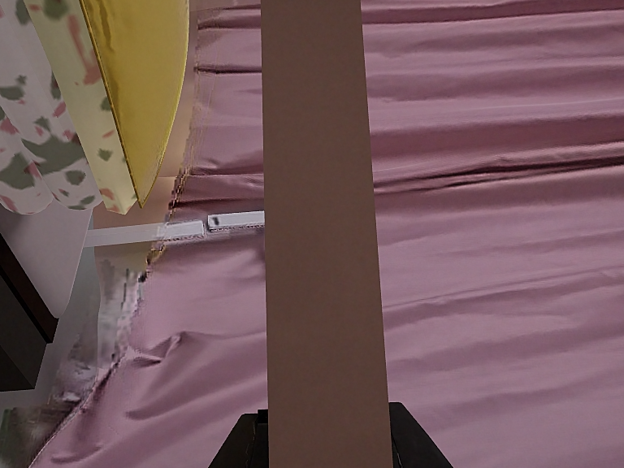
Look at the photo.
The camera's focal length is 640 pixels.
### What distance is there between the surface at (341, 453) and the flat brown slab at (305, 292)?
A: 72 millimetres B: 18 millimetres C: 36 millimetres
B

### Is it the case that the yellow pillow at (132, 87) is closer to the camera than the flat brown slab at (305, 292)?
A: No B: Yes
A

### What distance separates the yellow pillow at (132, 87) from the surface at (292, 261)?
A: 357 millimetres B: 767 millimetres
B

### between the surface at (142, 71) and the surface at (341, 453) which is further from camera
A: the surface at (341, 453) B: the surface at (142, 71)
B

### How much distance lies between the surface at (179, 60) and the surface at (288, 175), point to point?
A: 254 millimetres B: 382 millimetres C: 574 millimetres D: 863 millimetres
D

